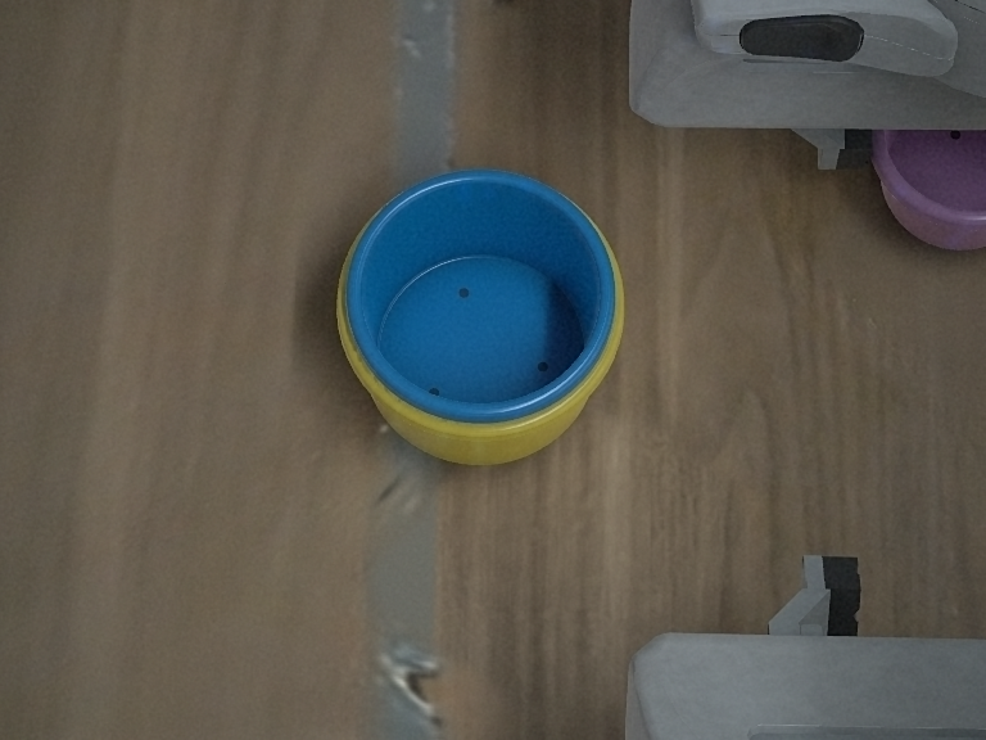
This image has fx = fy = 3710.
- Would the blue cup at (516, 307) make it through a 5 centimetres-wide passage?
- no
